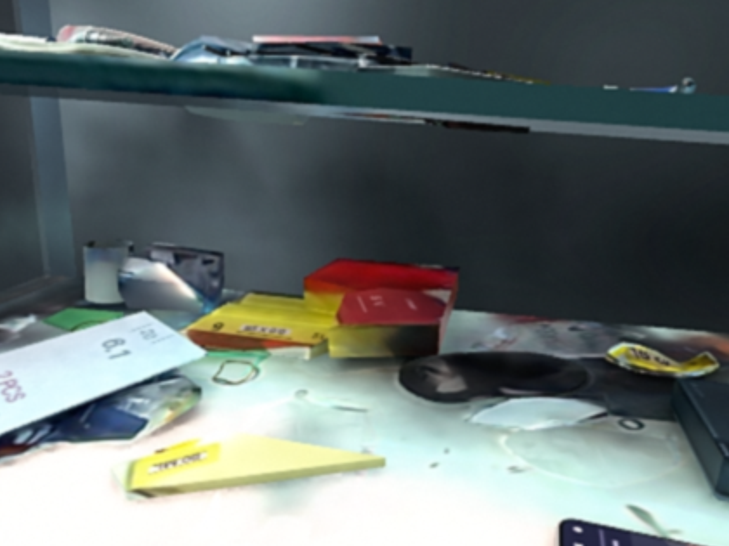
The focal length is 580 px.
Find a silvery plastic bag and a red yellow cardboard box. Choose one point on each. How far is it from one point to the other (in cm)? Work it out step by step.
Silvery plastic bag: pixel (150, 273), depth: about 63.5 cm
Red yellow cardboard box: pixel (405, 295), depth: about 57.1 cm
Offset across the image: about 28.3 cm
Depth offset = 63.5 - 57.1 = 6.4 cm
Distance = sqrt(offset across the image^2 + depth offset^2) = sqrt(28.3^2 + 6.4^2) = 29.0 cm
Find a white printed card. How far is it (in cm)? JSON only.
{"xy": [96, 371], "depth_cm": 41.5}
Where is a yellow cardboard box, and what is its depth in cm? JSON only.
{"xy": [292, 321], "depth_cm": 58.1}
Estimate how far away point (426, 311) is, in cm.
54.4
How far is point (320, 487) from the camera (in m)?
0.356
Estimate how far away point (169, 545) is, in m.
0.301
